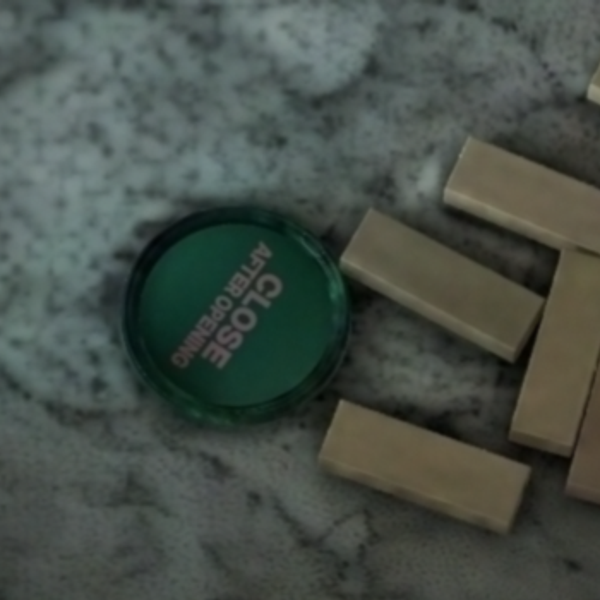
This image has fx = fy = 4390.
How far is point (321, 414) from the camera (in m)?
1.64
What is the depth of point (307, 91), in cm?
168.7
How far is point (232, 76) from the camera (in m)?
1.69
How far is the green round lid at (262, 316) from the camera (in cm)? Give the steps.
Actual span ≈ 8.7 cm
Endpoints: (120, 316), (351, 316)
Apparent span = 351 - 120 = 231 px
Distance from the camera = focal length × actual span / apparent span = 4390 × 8.7 / 231 = 165.3 cm
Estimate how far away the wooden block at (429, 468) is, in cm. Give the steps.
Actual span ≈ 7.6 cm
Endpoints: (327, 432), (520, 501)
Apparent span = √((520 - 327)² + (501 - 432)²) = 205 px
Distance from the camera = focal length × actual span / apparent span = 4390 × 7.6 / 205 = 162.8 cm
